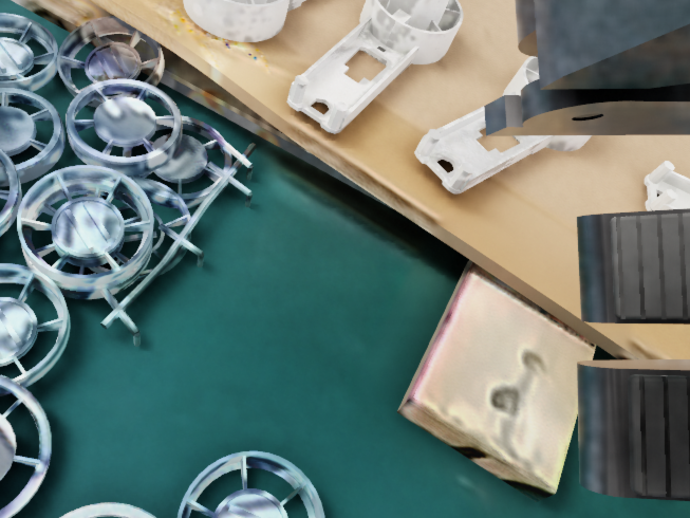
Where along the depth axis is the white housing @ (413, 11), counting from the camera (cm)? approx. 23.9 cm
Farther one, pixel (532, 60) or pixel (564, 297)? pixel (532, 60)
How far is pixel (415, 124) from me, looking through this camera (cm)? approx. 23.2 cm
For this image, determine the depth of pixel (261, 70). Report lengths in cm. approx. 22.5 cm
Report the point-to-point distance between the white housing @ (413, 11) and pixel (261, 70). Report lengths in cm. approx. 6.4 cm
From the camera's point of view, which is nearer: pixel (328, 220) or pixel (595, 73)? pixel (595, 73)
What's the spatial distance between pixel (564, 297) and pixel (595, 73) (cm)? approx. 17.3 cm
